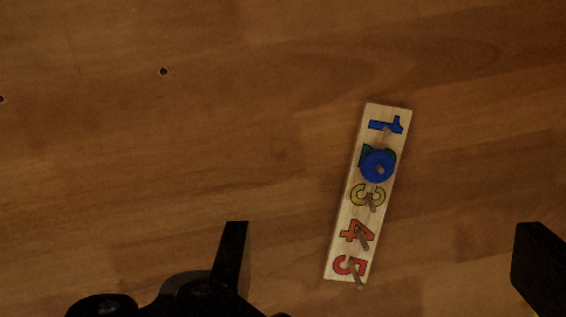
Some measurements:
Input: How far do I need to slide sideways to line up with point column 215, row 121?
Options: 4.1 inches to the left | 4.1 inches to the right
Output: 4.1 inches to the left
Input: Distance the end effector must still advance to draw even with the blue disk near column 368, row 166?
Options: 9.3 inches | 14.1 inches
Output: 14.1 inches
Input: Tell me the sideways offset of point column 224, row 162 relative to the end effector.
Options: 3.8 inches to the left | 3.8 inches to the right
Output: 3.8 inches to the left
Input: How far do the fingertips need to slide left or right to match up with point column 259, row 221?
Options: 2.3 inches to the left | 2.3 inches to the right
Output: 2.3 inches to the left
Input: how far away is point column 215, row 121 from the camera in this shot
Options: 13.8 inches | 30.5 inches | 45.3 inches | 20.5 inches
Output: 20.5 inches
